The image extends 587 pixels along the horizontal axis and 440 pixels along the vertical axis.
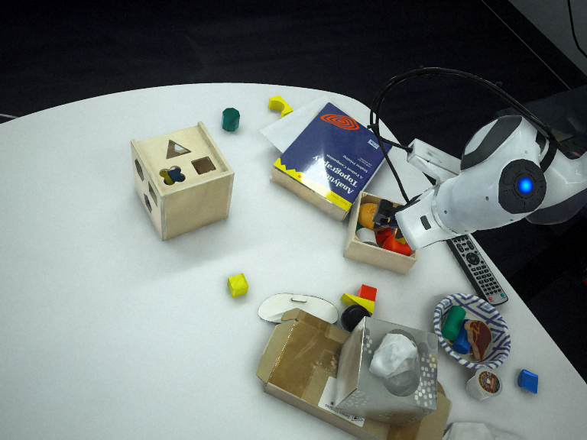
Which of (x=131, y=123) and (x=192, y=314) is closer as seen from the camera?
(x=192, y=314)

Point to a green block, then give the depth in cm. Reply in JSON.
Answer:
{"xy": [455, 312], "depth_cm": 92.8}

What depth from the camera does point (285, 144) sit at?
1.073m

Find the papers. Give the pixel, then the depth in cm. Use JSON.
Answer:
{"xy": [290, 125], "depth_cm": 110.5}

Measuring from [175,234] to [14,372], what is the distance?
34.2cm

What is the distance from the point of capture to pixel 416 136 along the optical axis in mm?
2391

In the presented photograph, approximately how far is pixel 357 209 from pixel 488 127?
33.7 cm

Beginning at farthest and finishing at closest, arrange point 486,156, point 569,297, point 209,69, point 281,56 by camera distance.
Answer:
point 281,56 → point 209,69 → point 569,297 → point 486,156

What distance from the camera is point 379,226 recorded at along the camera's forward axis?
3.020 ft

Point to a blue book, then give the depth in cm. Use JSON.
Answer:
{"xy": [332, 173], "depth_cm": 105.9}

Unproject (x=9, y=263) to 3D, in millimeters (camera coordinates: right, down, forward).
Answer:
(-491, 75, 855)

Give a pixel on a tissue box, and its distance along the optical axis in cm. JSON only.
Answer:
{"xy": [394, 378], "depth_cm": 68.1}

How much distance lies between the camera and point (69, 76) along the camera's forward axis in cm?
217.6

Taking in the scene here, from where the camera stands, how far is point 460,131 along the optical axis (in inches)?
97.57

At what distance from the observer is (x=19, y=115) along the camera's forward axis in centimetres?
199.9

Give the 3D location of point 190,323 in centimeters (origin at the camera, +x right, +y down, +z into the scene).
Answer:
(-17.8, 17.9, 85.6)

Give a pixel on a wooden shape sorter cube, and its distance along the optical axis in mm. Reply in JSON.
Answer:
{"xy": [196, 164], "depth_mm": 1024}

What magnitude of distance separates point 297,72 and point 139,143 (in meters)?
1.740

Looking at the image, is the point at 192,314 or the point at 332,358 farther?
the point at 192,314

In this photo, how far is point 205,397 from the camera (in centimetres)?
79.0

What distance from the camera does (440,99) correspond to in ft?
8.511

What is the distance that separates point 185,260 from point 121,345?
0.621ft
